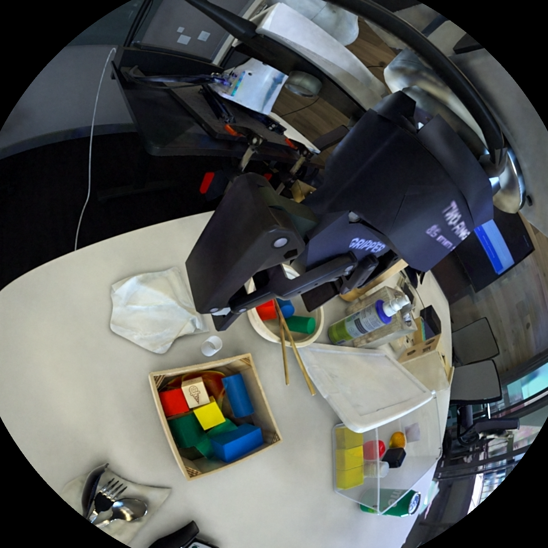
how far away is the white lid at (357,395) from the camera in this shot
In centimeters, please.
28.1 cm
How far is the chair at (484,386) from me, looking through this camera, in centimeters?
66.8 cm
Which sits closer to the camera, the point at (50,236) or the yellow cube at (212,411), in this frame?
the yellow cube at (212,411)
depth from camera for the white napkin at (143,323)
In centimeters, please.
25.4 cm
What is the depth value of the spray bottle at (363,320), in centimeters?
37.1 cm
Tell which is farther away: the point at (219,271) or the point at (62,281).
the point at (62,281)
